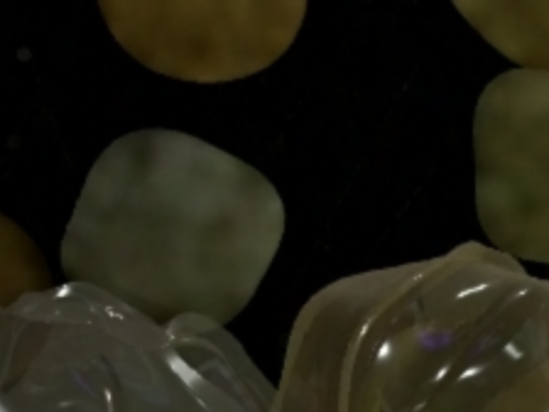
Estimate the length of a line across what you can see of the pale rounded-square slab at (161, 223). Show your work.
True size ≈ 2.3 cm
Edges: (83, 184), (264, 275)
Size in pixels = sqrt((264 - 83)^2 + (275 - 184)^2) = 203 px
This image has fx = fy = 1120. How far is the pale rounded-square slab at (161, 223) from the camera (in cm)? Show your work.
Distance = focal length * true size / size in pixels = 1120 * 2.3 / 203 = 12.7 cm
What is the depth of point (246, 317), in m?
0.151
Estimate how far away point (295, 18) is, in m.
0.128
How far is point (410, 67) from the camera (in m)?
0.134
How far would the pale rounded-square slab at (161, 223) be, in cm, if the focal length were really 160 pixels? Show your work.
Distance = focal length * true size / size in pixels = 160 * 2.3 / 203 = 1.8 cm
